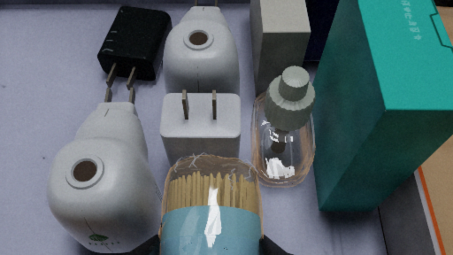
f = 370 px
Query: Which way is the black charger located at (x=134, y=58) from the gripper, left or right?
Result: left
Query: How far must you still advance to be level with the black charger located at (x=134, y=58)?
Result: 6.9 cm
